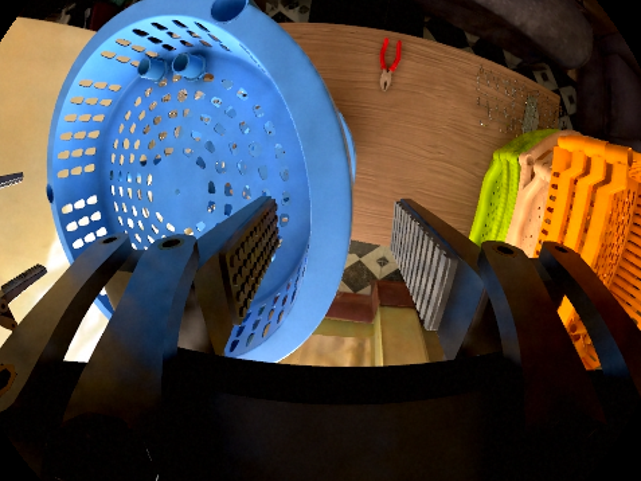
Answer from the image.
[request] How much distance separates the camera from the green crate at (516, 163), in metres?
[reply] 0.41 m
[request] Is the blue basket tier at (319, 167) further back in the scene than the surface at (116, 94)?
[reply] No
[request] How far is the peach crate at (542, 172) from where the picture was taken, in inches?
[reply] 13 in
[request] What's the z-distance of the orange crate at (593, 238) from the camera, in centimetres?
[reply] 18 cm
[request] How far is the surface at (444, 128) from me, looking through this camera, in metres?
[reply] 0.56 m
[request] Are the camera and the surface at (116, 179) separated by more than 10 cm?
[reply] Yes
